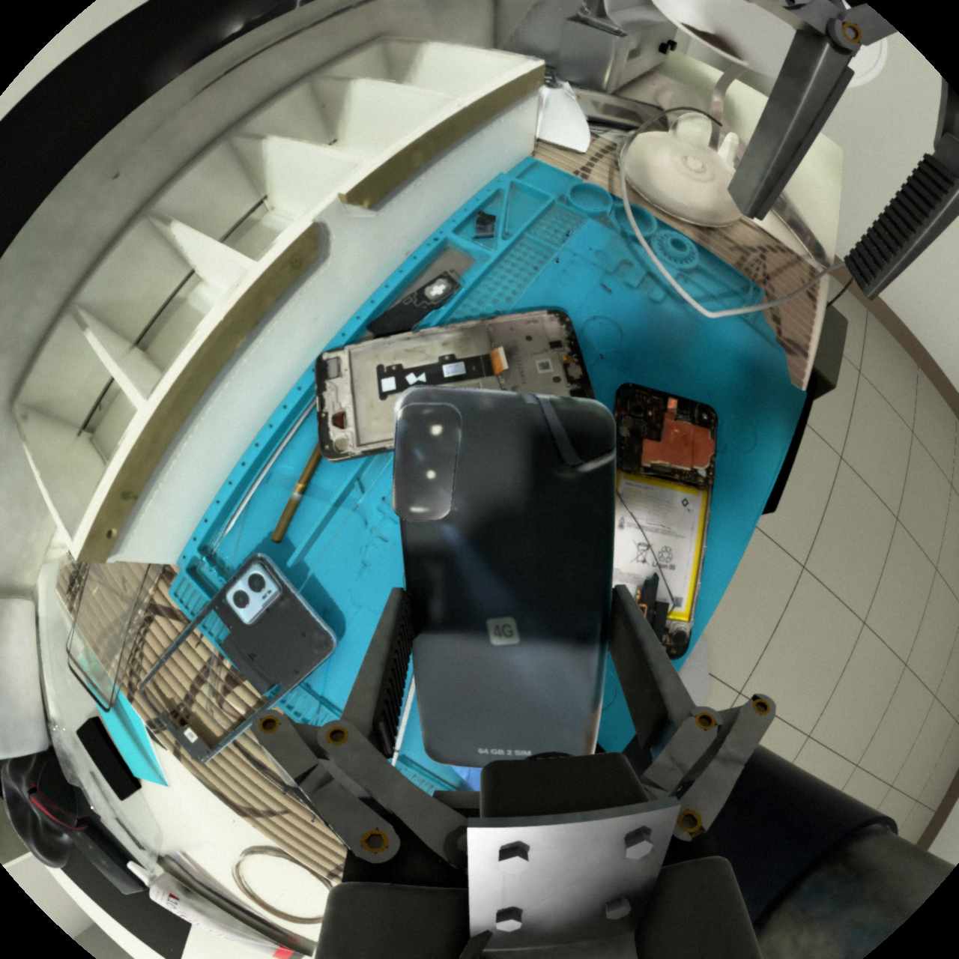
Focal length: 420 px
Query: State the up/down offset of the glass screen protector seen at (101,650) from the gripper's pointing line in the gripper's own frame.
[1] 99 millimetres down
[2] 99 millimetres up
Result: [1]
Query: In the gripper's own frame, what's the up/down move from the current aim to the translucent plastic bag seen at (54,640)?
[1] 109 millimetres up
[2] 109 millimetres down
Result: [2]
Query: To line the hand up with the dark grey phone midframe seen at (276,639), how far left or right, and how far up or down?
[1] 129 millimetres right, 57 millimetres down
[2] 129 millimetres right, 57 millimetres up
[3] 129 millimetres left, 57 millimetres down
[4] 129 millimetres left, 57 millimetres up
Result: [3]
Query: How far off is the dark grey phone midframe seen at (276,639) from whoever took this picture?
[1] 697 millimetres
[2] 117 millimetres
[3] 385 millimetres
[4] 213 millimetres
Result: [4]
